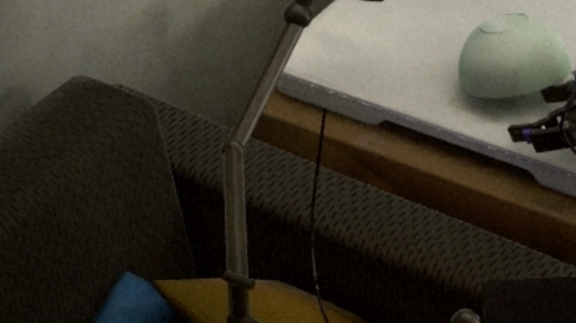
1. Could you tell me whether the green bowl near 526,50 would fit into a gap 0.2 ft wide?
(A) Yes (B) No
(B) No
2. What's the distance to the green bowl near 526,50 from the camera position?
(A) 4.6 ft (B) 9.0 ft
(B) 9.0 ft
